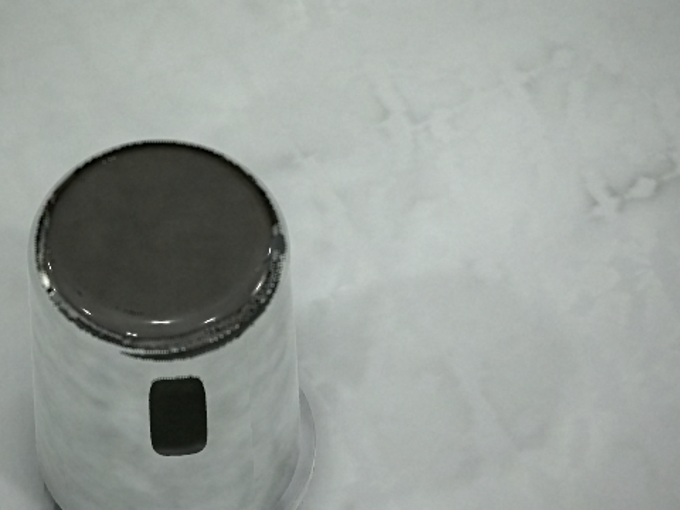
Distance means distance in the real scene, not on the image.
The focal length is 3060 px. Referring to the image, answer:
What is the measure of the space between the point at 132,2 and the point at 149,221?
11.8 centimetres

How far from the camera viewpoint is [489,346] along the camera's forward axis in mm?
543

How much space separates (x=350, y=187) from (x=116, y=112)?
1.83 inches

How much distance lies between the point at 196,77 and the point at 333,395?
0.245 ft

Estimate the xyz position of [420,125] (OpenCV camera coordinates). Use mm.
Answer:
(15, -24, 570)

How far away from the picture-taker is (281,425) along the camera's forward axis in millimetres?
503

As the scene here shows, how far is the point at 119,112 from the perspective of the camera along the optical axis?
0.570 meters

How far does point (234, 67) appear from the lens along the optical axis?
0.577 m

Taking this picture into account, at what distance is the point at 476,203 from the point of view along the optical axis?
560mm

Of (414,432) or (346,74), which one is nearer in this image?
(414,432)

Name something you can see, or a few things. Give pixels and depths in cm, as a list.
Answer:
- tapered cylinder [135,244]: 47.4 cm

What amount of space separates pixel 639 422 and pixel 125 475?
0.314 ft

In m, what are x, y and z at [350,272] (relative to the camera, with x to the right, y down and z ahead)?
(0.002, 0.003, 0.551)

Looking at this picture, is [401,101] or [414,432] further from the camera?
[401,101]

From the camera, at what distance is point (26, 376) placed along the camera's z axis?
1.763 feet

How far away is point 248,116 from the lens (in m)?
0.570

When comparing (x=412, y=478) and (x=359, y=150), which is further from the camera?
(x=359, y=150)

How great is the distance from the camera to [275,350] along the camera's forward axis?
48.4 cm
